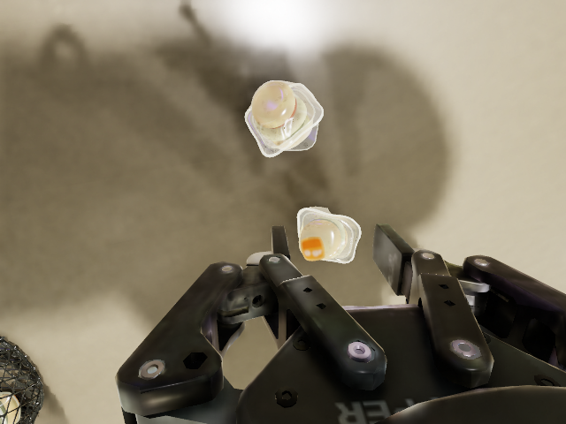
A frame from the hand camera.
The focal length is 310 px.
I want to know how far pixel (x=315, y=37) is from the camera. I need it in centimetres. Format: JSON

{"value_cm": 16.6}

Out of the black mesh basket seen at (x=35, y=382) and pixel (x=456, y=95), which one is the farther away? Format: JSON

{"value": "black mesh basket seen at (x=35, y=382)"}

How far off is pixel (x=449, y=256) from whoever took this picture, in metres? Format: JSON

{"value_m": 0.214}

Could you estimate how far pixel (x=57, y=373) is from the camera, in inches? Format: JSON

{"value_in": 9.1}

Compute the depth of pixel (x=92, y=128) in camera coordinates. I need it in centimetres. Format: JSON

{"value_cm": 17.6}

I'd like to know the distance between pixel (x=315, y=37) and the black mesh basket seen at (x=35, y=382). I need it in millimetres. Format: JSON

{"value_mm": 295}

